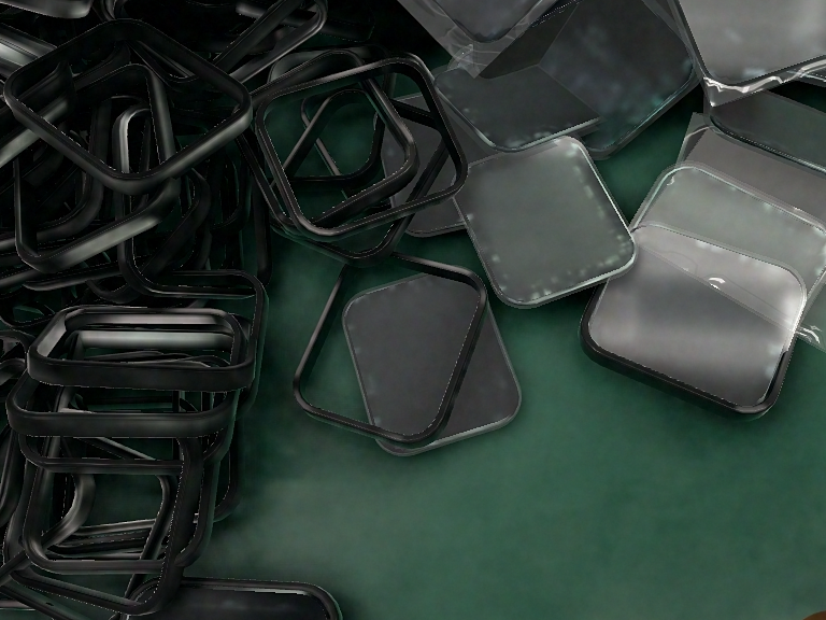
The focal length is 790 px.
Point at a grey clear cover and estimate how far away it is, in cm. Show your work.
Location: (550, 210)
Edges: (476, 251), (609, 190)
Size in the image = √((609 - 476)² + (251 - 190)²) = 146 px
True size ≈ 3.5 cm
Depth = focal length · true size / size in the image = 790 · 3.5 / 146 = 18.9 cm
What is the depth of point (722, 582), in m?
0.158
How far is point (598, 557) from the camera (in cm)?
16.2
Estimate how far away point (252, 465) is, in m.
0.176
